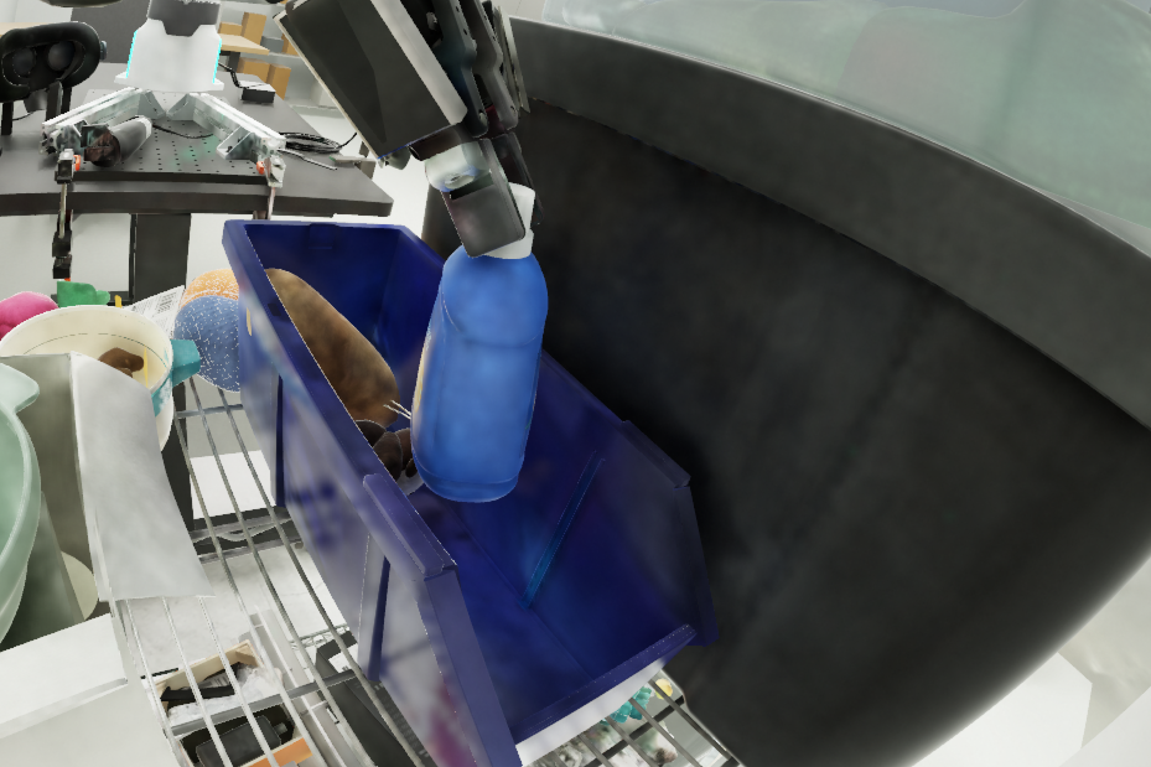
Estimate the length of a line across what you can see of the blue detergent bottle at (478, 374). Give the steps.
True span ≈ 12.3 cm
Edges: (454, 500), (517, 184)
Span in the image = √((517 - 454)² + (500 - 184)²) = 322 px
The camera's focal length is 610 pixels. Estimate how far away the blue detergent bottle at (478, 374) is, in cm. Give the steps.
Depth = focal length · true span / span in the image = 610 · 12.3 / 322 = 23.3 cm
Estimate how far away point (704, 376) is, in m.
0.27
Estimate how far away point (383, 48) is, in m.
0.14
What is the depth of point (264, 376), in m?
0.30
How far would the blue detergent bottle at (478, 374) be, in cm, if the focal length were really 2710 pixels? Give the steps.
Depth = focal length · true span / span in the image = 2710 · 12.3 / 322 = 103.5 cm
